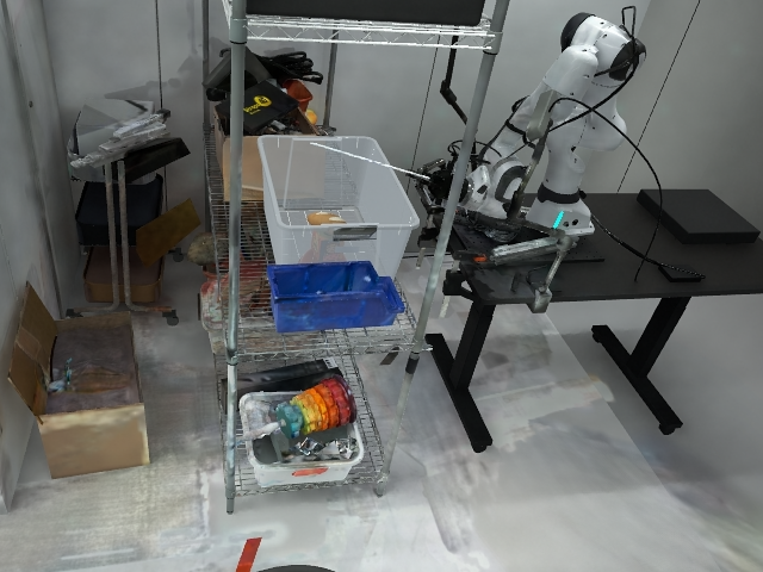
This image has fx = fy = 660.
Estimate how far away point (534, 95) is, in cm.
170.4
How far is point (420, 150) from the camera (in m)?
3.045
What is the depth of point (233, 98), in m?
1.261
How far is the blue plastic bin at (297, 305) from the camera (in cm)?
181.0
